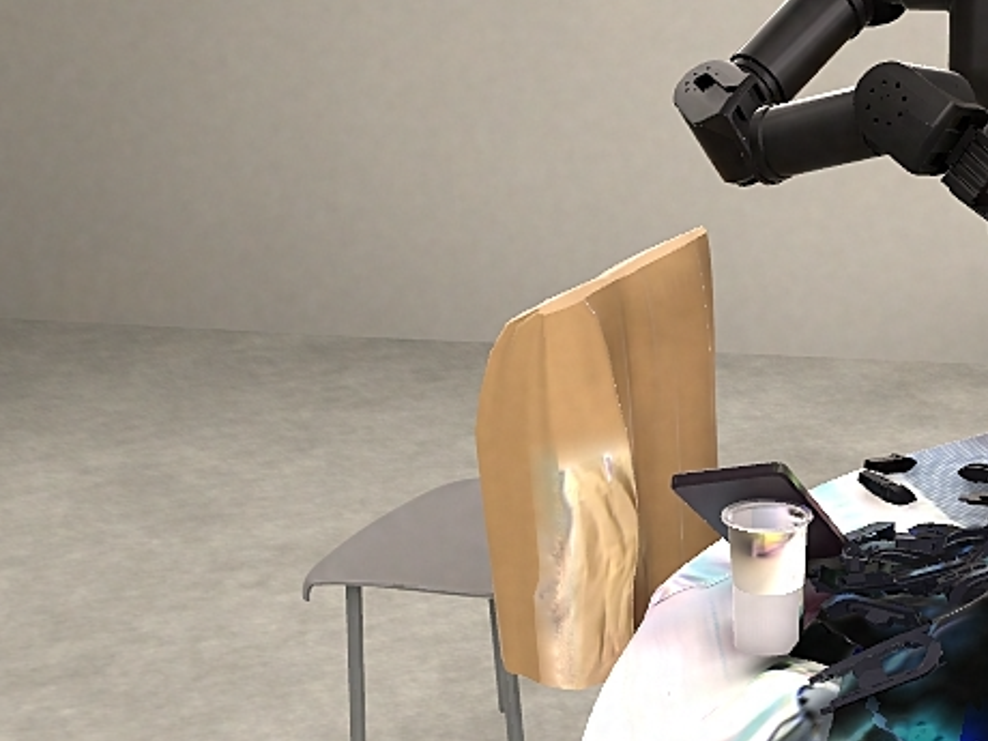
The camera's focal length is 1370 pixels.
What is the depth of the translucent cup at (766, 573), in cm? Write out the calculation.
True size ~ 9.7 cm
Endpoints: (766, 498), (766, 655)
Apparent size = 655 - 498 = 157 px
Distance from the camera = focal length * true size / apparent size = 1370 * 9.7 / 157 = 84.6 cm
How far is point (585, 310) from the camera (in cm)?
156.6
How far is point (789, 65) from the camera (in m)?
1.558
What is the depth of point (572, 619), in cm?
163.8
